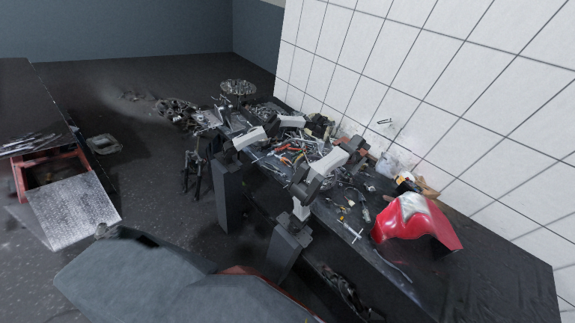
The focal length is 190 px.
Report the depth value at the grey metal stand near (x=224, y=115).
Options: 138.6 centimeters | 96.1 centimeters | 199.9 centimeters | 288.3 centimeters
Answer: 138.6 centimeters
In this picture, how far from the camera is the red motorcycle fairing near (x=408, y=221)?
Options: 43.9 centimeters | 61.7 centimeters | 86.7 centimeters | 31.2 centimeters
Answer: 86.7 centimeters
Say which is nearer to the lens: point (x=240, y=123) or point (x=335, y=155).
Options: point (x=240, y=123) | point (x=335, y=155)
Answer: point (x=335, y=155)
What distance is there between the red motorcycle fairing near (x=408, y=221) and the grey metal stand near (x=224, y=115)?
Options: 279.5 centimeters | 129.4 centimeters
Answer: 129.4 centimeters
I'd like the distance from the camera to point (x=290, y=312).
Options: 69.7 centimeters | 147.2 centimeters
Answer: 69.7 centimeters
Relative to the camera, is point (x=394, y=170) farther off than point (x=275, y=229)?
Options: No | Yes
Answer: Yes
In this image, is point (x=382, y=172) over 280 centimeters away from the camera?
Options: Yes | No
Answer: No
